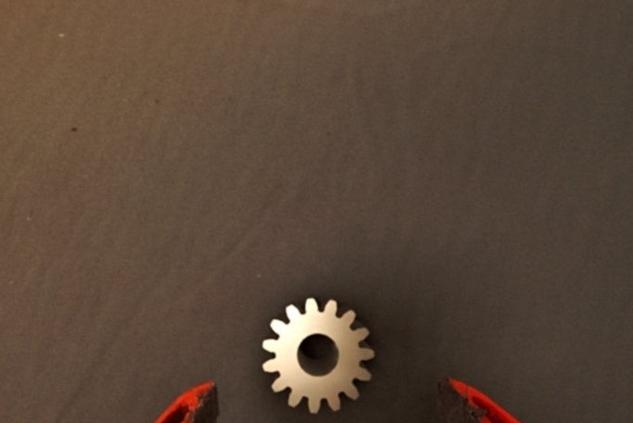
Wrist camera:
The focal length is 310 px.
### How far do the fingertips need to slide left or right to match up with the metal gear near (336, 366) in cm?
right: 0.6

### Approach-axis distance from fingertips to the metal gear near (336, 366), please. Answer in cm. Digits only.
2.5

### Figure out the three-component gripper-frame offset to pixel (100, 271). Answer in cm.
left: 10.4; up: 2.2; forward: 6.3

